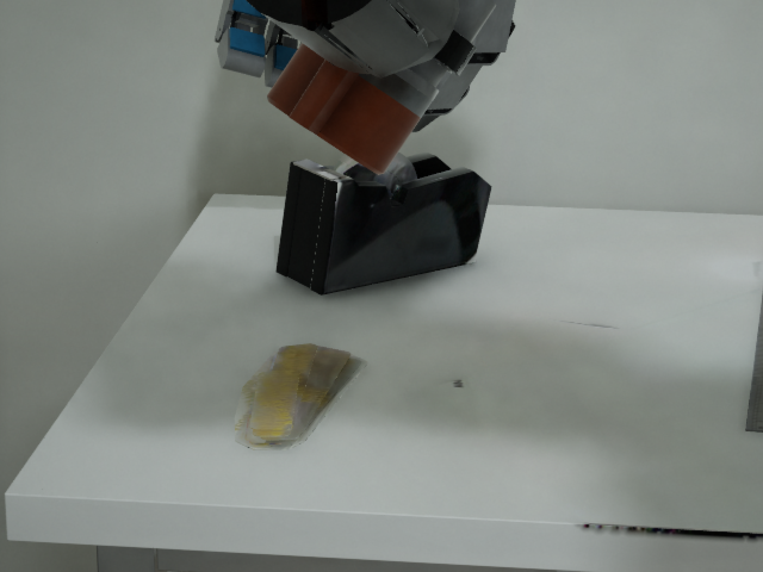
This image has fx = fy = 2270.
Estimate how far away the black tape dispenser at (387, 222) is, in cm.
142.7
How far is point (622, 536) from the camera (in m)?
1.066
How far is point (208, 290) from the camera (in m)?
1.379
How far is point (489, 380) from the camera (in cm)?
124.0
